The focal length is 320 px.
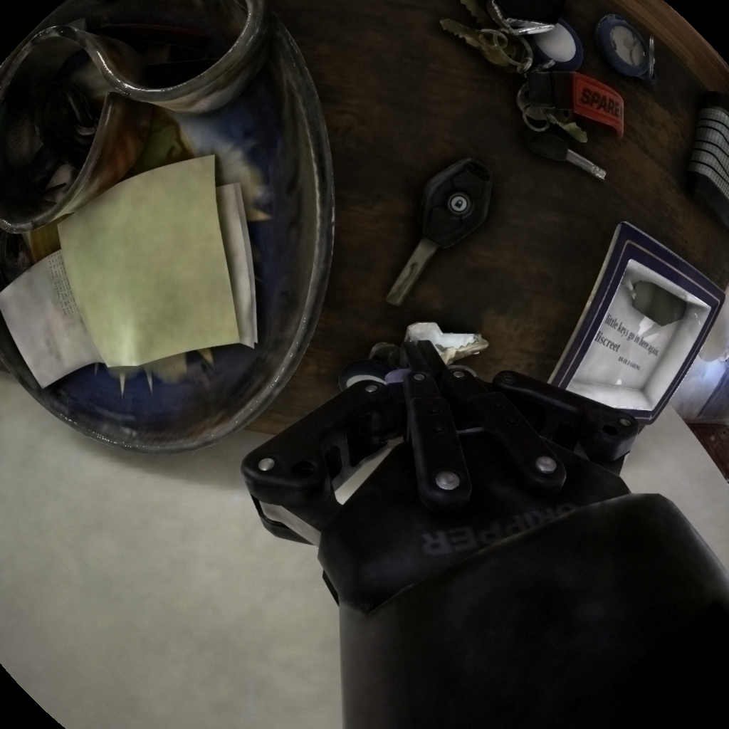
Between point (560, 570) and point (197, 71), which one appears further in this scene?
point (197, 71)

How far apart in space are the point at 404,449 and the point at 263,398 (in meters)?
0.09

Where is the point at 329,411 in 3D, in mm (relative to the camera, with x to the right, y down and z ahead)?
(-11, 15, 100)

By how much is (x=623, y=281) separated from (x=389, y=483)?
200 mm

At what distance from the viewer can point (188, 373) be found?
7.04 inches

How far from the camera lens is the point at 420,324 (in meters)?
0.17

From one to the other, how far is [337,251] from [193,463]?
0.597ft

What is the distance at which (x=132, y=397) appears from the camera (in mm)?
183

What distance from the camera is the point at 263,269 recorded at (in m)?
0.14

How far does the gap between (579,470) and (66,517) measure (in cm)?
28.4

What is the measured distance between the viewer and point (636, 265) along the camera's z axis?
0.14 meters

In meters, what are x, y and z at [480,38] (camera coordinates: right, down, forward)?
(0.054, -0.152, 0.090)

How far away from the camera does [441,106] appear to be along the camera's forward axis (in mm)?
117

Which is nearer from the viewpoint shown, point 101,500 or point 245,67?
point 245,67

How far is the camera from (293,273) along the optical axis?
0.445 ft

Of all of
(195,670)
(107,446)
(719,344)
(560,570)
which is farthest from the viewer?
(719,344)

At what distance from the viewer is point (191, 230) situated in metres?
0.13
